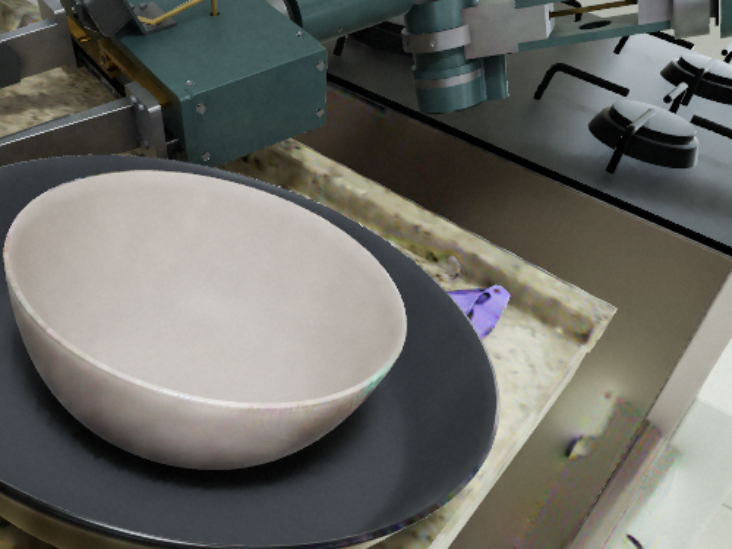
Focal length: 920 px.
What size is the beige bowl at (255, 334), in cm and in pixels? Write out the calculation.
Real size ≈ 14.3 cm
Opposite edges: (4, 267), (384, 376)
Size in the image = √((384 − 4)² + (376 − 267)²) = 395 px
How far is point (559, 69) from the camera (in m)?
0.784
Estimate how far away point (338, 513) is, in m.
0.339
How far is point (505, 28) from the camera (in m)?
0.545
